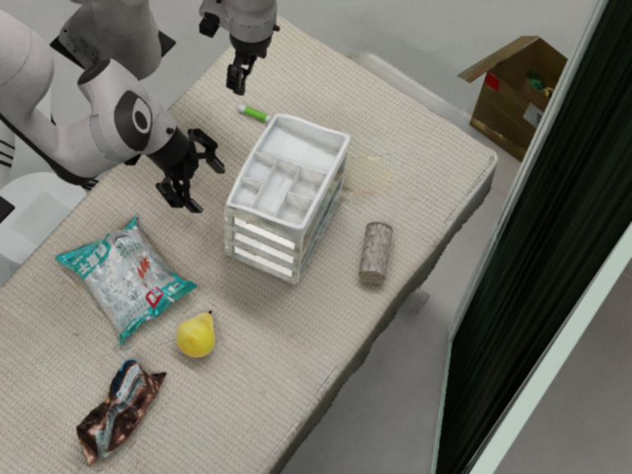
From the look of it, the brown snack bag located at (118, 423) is 209 cm from the camera.
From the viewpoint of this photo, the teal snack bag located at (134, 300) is 221 cm away.
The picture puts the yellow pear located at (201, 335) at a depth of 215 cm.
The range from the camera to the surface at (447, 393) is 291 cm.
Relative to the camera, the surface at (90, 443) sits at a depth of 207 cm.
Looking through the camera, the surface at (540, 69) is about 322 cm away.
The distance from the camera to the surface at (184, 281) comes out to 223 cm.
